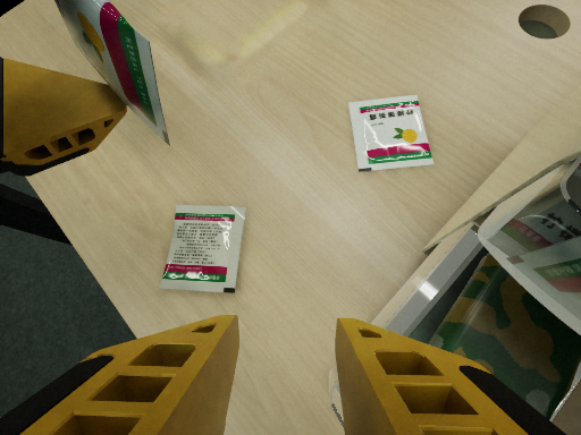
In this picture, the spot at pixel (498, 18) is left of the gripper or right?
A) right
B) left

A

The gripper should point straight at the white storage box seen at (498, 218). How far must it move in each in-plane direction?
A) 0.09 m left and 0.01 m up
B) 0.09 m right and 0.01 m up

B

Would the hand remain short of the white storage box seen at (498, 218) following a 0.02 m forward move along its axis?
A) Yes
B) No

A

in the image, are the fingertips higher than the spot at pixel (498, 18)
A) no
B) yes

A

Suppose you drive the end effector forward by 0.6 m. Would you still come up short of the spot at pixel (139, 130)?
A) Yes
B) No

B

